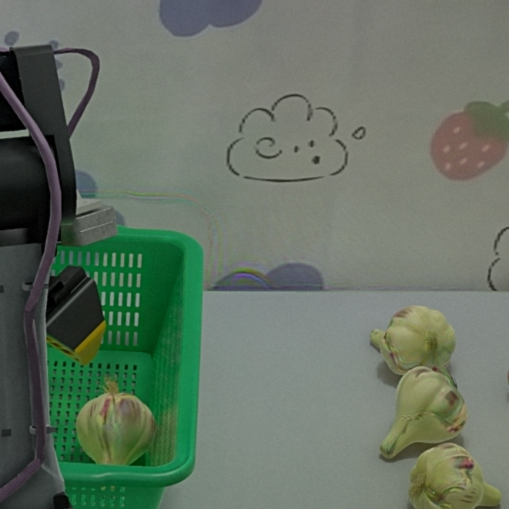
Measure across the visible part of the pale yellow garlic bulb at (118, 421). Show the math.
Physical span: about 6.1 cm
Opposite edges: (90, 457), (137, 398)
Span in pixels = sqrt((137 - 90)^2 + (457 - 398)^2) = 75 px
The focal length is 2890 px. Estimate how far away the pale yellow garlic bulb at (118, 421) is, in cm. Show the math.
Depth = focal length * physical span / span in pixels = 2890 * 6.1 / 75 = 235.1 cm
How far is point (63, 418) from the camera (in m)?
2.37
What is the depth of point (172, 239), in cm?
240.6
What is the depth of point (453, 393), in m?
2.33
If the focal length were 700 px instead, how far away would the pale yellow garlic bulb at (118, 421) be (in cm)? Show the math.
Depth = focal length * physical span / span in pixels = 700 * 6.1 / 75 = 56.9 cm
